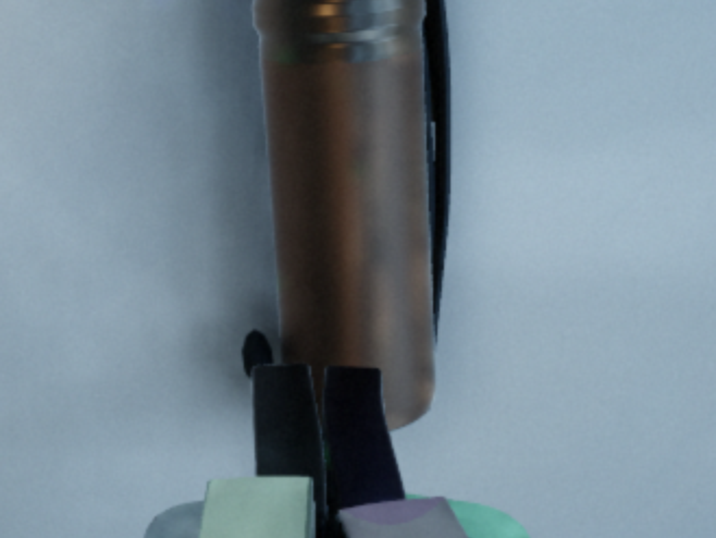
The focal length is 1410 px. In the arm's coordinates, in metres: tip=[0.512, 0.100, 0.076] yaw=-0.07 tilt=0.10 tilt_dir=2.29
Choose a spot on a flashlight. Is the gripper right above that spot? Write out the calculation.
Flashlight: at (355, 218)
Going straight down, the gripper lands at: (323, 318)
Error right in the image ≈ 0.005 m
Error up in the image ≈ 0.016 m
Image right, in the arm's axes = (cos(yaw), sin(yaw)) = (cos(-0.07), sin(-0.07)) = (0.998, -0.070)
Image up, in the arm's axes = (-sin(yaw), cos(yaw)) = (0.070, 0.998)
Move = error right × image right + error up × image up = 0.005 × (0.998, -0.070) + 0.016 × (0.070, 0.998) = (0.006, 0.016) m
Goal = tip + move = (0.512, 0.100) + (0.006, 0.016) = (0.518, 0.116) m
Length of the move = √(0.006² + 0.016²) = 0.017 m
Lined up (within 0.02 m)? 0.017 < 0.02, so yes
